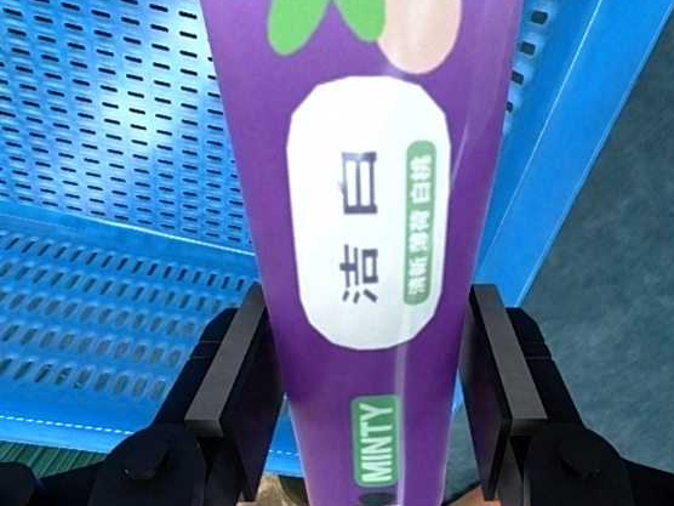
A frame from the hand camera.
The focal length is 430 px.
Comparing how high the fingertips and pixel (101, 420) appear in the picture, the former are higher.
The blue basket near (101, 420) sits 145 millimeters from the gripper's fingertips.
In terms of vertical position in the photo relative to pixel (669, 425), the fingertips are further up.
